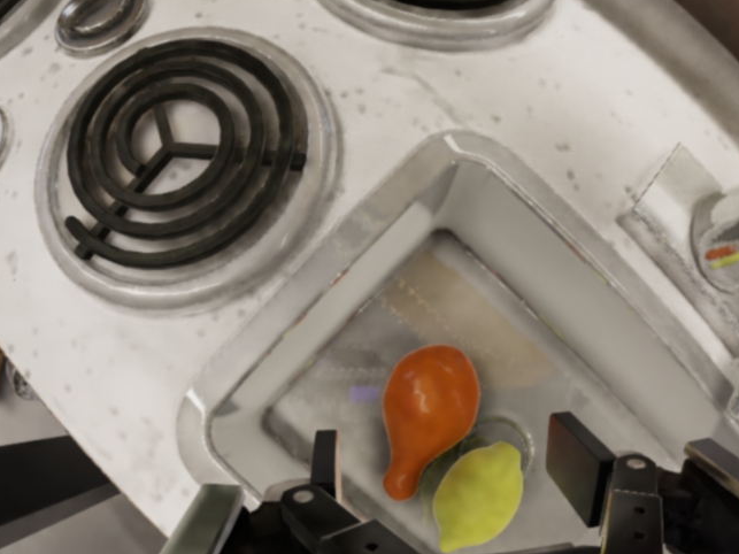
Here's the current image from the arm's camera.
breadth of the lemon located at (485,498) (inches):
1.7
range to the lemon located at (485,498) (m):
0.222
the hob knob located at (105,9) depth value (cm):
19.2
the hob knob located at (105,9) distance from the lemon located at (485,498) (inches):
11.6
